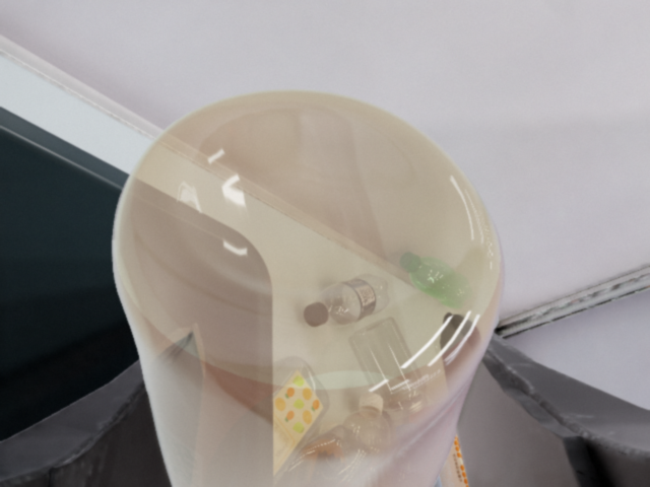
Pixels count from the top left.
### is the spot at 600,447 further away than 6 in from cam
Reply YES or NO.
NO

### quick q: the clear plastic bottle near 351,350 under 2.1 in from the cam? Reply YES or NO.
NO

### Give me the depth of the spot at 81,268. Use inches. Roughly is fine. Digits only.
14

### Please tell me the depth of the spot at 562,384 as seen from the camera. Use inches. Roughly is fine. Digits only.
4

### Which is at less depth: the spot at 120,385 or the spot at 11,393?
spot at 120,385

